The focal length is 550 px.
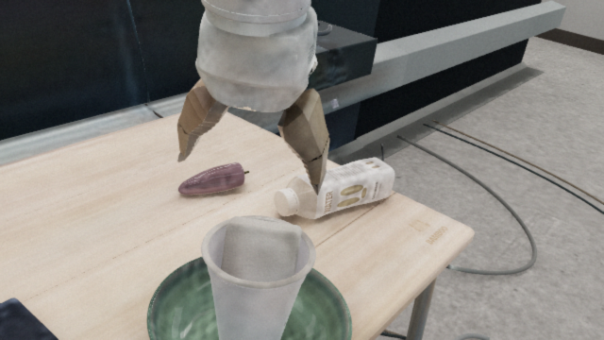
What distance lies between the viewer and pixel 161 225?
2.456ft

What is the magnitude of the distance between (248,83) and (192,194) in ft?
1.427

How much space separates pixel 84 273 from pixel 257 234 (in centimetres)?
25.6

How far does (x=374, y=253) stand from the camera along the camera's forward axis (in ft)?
2.473

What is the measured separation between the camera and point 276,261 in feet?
1.714

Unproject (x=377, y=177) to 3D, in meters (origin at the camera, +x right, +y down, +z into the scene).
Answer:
(0.117, 0.011, 0.842)

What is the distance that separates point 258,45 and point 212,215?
428mm

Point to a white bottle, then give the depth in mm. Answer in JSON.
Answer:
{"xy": [367, 184], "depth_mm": 835}

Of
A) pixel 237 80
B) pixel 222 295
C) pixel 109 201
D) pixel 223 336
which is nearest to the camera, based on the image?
pixel 237 80

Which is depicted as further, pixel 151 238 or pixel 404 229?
pixel 404 229

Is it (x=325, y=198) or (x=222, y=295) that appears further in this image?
(x=325, y=198)

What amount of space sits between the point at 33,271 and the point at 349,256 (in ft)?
1.284

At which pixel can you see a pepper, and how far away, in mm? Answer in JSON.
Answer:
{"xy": [218, 177], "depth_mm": 824}

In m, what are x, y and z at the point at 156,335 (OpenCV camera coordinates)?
(-0.137, 0.156, 0.515)

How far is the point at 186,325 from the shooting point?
1.873ft

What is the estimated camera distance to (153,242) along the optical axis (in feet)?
2.341

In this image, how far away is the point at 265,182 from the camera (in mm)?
886

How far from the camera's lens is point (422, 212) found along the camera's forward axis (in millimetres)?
865

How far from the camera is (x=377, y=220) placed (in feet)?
2.720
